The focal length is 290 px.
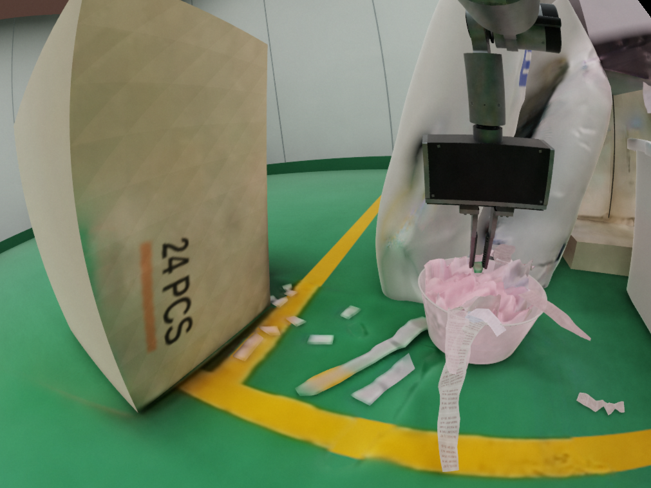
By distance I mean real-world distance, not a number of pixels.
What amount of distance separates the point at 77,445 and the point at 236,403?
9.21 inches

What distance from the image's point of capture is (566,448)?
18.0 centimetres

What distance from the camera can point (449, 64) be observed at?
1.106 feet

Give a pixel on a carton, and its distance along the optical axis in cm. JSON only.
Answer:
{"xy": [114, 84], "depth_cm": 16.6}

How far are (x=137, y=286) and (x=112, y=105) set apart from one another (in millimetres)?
177

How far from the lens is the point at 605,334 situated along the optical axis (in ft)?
1.031

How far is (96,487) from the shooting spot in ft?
0.539

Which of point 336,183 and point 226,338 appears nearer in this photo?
point 226,338

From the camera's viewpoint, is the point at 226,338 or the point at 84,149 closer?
the point at 84,149

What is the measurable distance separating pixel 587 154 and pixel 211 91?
641 mm

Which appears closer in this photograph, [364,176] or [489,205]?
[489,205]

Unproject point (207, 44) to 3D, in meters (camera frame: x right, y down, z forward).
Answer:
(-0.128, -0.229, 0.260)

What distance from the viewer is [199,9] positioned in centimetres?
22.6

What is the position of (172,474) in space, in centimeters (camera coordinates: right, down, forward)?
(-15.4, 23.8, 20.6)

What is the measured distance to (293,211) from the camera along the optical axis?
49.68 inches

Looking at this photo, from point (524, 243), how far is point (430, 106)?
323 mm

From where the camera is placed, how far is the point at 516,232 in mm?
493

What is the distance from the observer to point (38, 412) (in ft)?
0.781
